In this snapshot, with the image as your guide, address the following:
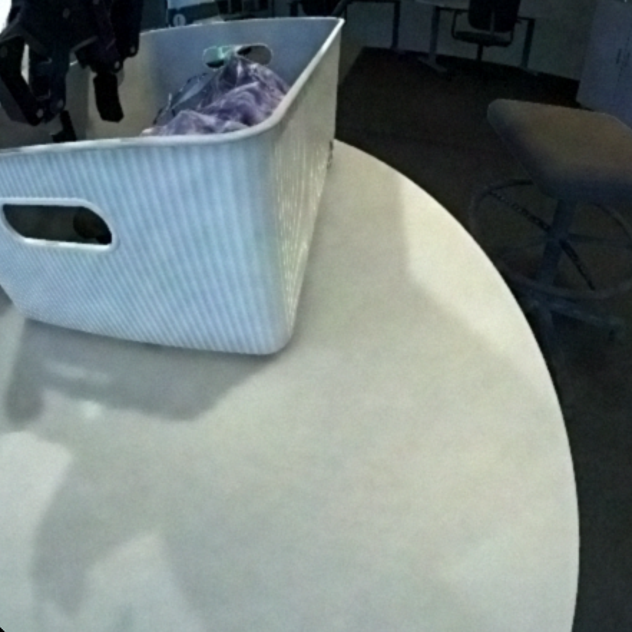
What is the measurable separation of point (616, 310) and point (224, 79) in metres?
1.435

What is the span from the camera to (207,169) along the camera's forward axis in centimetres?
15.1

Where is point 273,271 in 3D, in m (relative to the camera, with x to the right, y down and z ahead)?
(-0.023, -0.023, 0.208)

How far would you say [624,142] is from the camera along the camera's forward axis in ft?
1.941

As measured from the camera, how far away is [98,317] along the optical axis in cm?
26.0

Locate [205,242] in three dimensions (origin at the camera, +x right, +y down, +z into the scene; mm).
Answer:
(-55, -33, 184)

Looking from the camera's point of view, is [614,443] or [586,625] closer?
[586,625]

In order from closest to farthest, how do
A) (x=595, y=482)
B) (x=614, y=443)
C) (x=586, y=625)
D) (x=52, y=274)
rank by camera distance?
(x=52, y=274) → (x=586, y=625) → (x=595, y=482) → (x=614, y=443)

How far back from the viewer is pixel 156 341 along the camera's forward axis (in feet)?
0.890

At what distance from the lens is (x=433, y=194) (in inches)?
66.27

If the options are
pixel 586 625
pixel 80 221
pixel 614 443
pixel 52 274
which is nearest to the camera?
pixel 52 274

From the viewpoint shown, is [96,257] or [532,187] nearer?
[96,257]

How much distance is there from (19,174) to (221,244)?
0.129 meters

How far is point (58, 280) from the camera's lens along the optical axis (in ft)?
0.764

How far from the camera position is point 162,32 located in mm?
404

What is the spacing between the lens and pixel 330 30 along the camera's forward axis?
383 millimetres

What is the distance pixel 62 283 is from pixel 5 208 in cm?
13.0

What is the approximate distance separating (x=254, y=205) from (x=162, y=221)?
0.159 feet

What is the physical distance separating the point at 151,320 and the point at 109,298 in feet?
0.104

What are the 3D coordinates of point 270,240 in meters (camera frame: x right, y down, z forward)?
(-0.023, -0.037, 0.191)

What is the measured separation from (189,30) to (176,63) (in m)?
0.051

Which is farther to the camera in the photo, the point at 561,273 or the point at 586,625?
the point at 561,273

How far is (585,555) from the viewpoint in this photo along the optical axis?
26.12 inches
